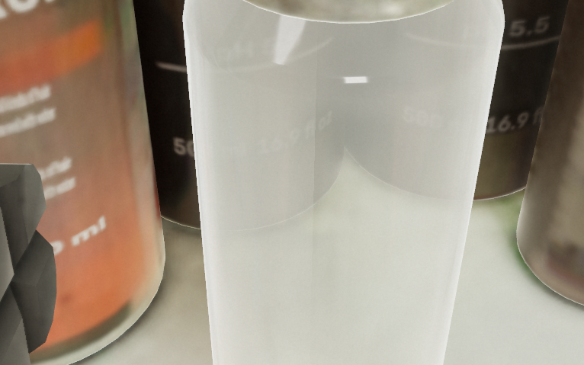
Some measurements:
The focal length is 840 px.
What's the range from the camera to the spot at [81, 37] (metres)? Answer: Somewhere near 0.142 m.
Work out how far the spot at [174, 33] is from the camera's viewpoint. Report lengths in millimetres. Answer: About 178 mm from the camera.
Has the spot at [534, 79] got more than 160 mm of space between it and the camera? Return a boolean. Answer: True
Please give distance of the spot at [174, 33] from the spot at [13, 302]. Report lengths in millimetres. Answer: Somewhere around 114 mm.
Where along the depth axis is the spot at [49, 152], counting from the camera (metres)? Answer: 0.148 m from the camera.
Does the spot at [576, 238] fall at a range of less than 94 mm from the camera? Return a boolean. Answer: False
